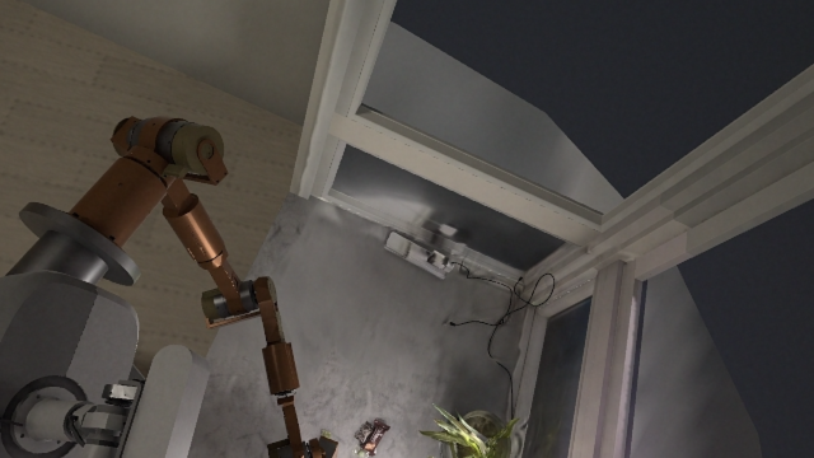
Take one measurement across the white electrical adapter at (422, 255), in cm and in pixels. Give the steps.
Physical span ≈ 21.2 cm
Endpoints: (388, 237), (450, 271)
Span in the image = √((450 − 388)² + (271 − 237)²) = 71 px
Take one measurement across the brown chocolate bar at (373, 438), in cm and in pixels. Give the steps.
Physical span ≈ 7.7 cm
Endpoints: (367, 450), (382, 423)
Span in the image = √((382 − 367)² + (450 − 423)²) = 31 px
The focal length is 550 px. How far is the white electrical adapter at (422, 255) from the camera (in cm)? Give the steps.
Distance = focal length × physical span ÷ span in the image = 550 × 21.2 ÷ 71 = 164.2 cm
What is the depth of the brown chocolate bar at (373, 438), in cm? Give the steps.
Distance = focal length × physical span ÷ span in the image = 550 × 7.7 ÷ 31 = 136.6 cm
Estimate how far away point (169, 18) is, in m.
2.016
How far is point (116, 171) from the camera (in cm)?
77.2
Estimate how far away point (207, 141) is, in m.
0.816
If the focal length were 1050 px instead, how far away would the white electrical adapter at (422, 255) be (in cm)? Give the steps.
Distance = focal length × physical span ÷ span in the image = 1050 × 21.2 ÷ 71 = 313.5 cm
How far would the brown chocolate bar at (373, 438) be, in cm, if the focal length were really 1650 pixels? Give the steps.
Distance = focal length × physical span ÷ span in the image = 1650 × 7.7 ÷ 31 = 409.8 cm
